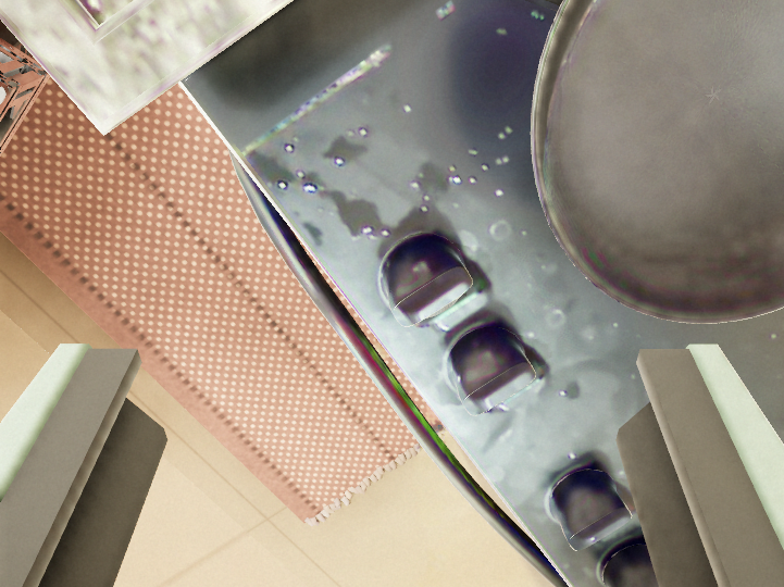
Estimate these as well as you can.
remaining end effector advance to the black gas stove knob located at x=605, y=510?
145 millimeters.
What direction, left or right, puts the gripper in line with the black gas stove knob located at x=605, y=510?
Right.
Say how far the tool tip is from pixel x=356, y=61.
203 millimeters.
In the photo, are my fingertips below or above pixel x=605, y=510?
Above.
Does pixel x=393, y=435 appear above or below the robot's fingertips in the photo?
Below.
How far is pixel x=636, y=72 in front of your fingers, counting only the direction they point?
181 millimeters.
